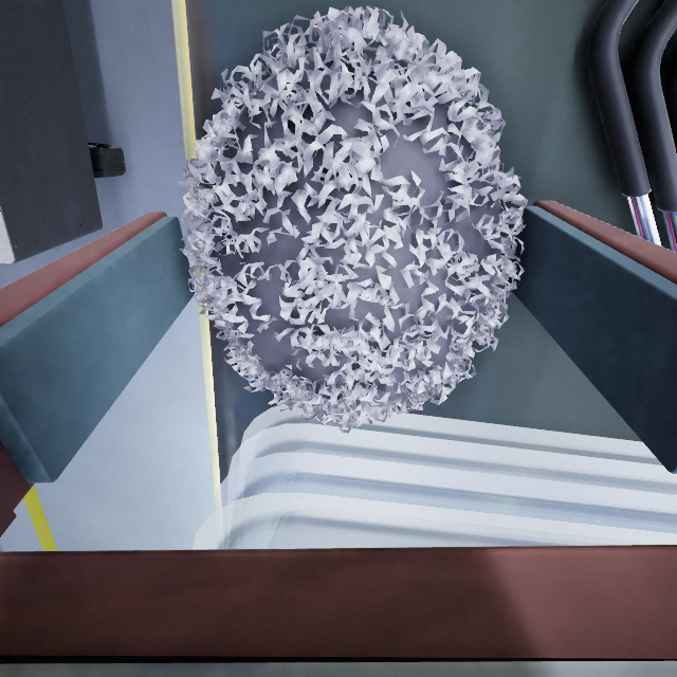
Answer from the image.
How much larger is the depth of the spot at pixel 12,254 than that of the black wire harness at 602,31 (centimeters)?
approx. 39.0 cm

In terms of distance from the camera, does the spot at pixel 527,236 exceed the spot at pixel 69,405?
yes

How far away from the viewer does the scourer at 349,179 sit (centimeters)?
approx. 7.1 cm

